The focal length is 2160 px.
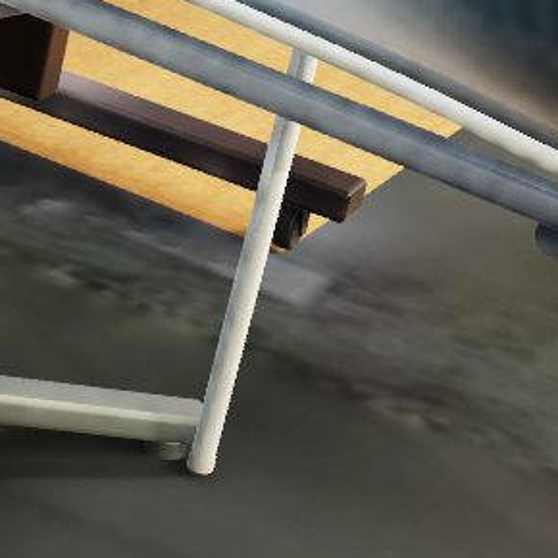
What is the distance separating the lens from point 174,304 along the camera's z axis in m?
1.660

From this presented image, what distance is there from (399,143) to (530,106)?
0.157 feet

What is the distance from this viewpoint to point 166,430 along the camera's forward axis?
4.695 ft

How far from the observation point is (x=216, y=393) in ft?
4.577

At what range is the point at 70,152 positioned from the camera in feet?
6.191

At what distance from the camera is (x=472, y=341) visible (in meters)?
1.724

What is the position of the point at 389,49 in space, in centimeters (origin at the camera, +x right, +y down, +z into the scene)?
(3.9, -8.0, 75.5)

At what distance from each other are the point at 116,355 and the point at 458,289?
0.368 m

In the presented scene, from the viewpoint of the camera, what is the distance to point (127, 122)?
178.9 cm

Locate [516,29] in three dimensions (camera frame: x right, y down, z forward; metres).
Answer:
(0.094, -0.099, 0.854)

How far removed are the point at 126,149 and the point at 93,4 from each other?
110.0cm

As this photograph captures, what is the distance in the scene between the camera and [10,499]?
1.355 meters

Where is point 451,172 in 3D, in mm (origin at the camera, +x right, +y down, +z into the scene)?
(60, -37, 753)

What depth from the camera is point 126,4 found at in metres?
2.301

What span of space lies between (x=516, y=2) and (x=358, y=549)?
584mm

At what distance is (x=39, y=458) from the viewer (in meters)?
1.407
